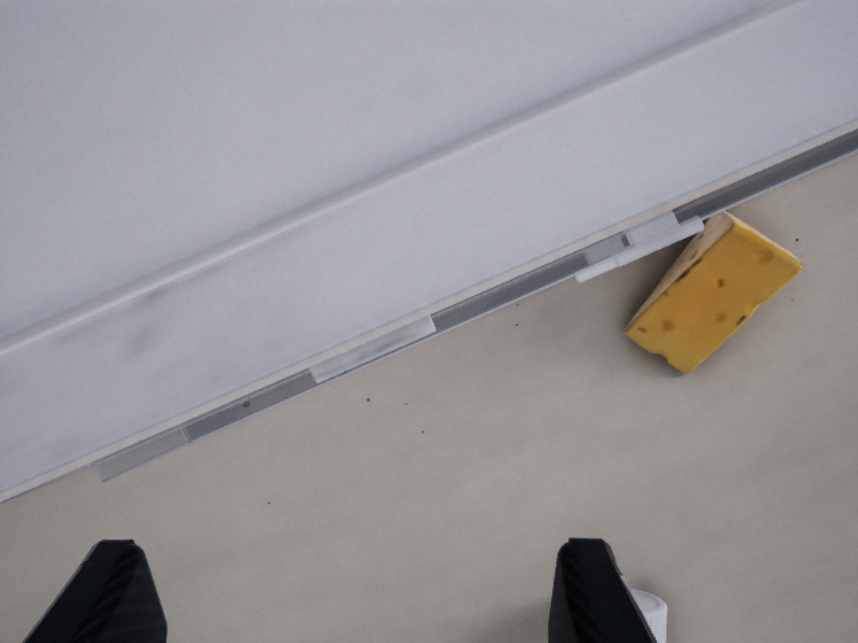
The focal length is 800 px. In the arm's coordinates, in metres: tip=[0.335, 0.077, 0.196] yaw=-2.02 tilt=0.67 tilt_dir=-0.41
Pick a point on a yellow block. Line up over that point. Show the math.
Yellow block: at (725, 268)
Where the gripper would land: (423, 415)
Gap right in the picture ≈ 0.121 m
Gap up in the picture ≈ 0.062 m
Picture right, in the arm's axes = (cos(yaw), sin(yaw)) = (cos(-2.02), sin(-2.02)) = (-0.434, -0.901)
Picture up, in the arm's axes = (-sin(yaw), cos(yaw)) = (0.901, -0.434)
Move = gap right * picture right + gap up * picture up = 0.121 * (-0.434, -0.901) + 0.062 * (0.901, -0.434) = (0.003, -0.136) m
Goal = tip + move = (0.335, 0.077) + (0.003, -0.136) = (0.338, -0.059) m
Distance to move = sqrt(0.003^2 + (-0.136)^2) = 0.136 m
Lined up before moving (within 0.02 m)? 0.136 >= 0.02, so no
